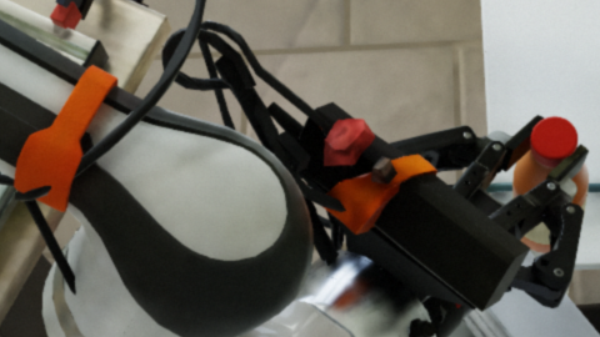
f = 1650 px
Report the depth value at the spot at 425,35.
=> About 2370 mm
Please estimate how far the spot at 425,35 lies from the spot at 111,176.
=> About 1662 mm
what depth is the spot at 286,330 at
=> About 840 mm
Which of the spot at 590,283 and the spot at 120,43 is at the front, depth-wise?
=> The spot at 120,43
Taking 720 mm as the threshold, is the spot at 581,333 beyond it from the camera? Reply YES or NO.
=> YES
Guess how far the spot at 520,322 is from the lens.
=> About 1158 mm
